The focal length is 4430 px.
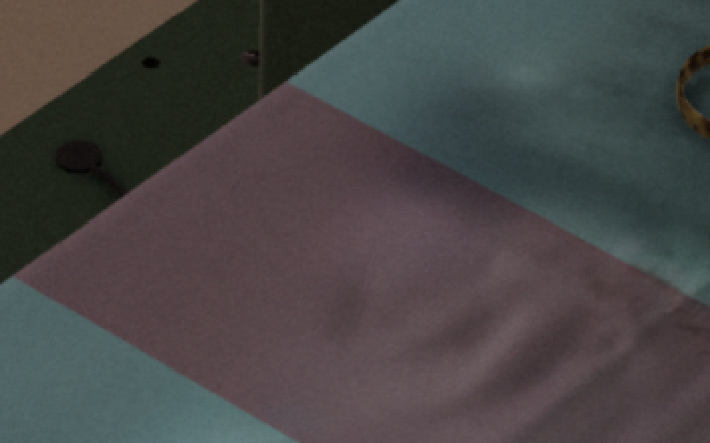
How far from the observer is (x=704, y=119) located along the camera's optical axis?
1.966m

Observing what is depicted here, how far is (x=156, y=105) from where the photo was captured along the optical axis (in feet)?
8.760

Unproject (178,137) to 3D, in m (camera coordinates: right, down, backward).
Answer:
(-0.105, -0.050, -2.647)

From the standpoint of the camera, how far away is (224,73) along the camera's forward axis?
8.845 feet

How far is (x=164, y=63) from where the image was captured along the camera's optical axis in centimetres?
270.2

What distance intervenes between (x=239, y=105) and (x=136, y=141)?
0.071 m

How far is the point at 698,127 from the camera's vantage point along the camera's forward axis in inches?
77.58

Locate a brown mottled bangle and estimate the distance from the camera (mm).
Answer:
(706, 125), 1966 mm

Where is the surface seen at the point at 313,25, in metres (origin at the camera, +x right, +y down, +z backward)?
(-0.021, -0.101, -2.263)

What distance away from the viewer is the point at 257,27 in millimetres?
2732

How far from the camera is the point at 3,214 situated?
8.492 ft

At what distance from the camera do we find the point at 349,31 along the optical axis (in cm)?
224.6
